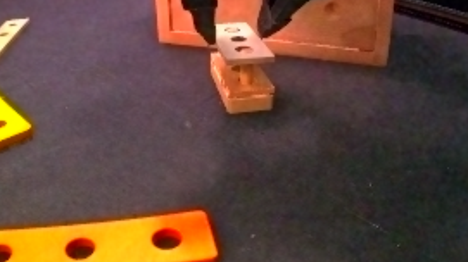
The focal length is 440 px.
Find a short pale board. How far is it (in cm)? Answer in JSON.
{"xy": [228, 49], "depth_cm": 27.7}
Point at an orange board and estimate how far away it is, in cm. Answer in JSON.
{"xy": [35, 252], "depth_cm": 16.5}
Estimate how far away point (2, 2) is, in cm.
61.0
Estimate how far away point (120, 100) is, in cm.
30.0
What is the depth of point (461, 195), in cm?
18.8
